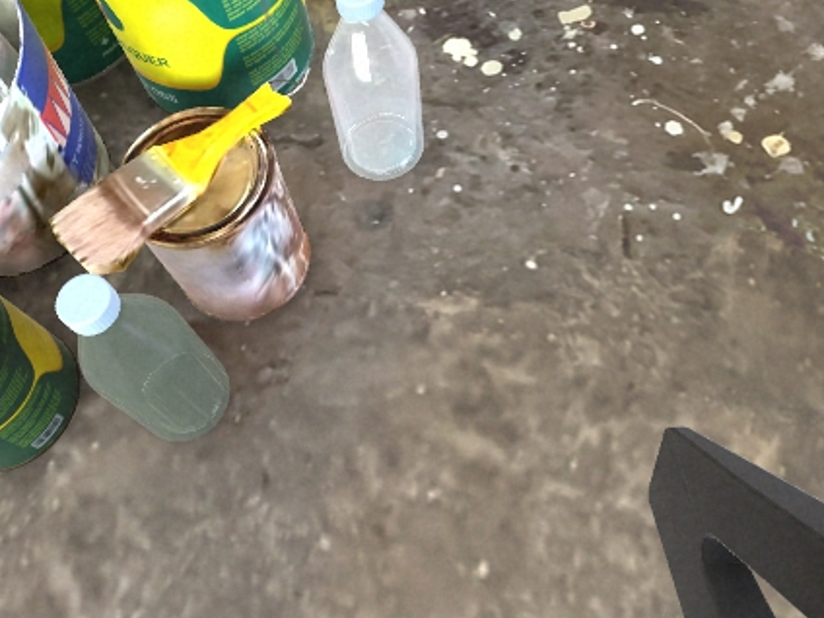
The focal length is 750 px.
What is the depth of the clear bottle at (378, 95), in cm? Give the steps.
Actual size ≈ 6.6 cm
Endpoints: (330, 105), (419, 88)
Size in the image = √((419 - 330)² + (105 - 88)²) = 91 px
Depth = focal length × actual size / size in the image = 750 × 6.6 / 91 = 54.4 cm
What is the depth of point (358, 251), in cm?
59.1
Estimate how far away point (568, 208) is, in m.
0.58
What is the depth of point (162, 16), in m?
0.56
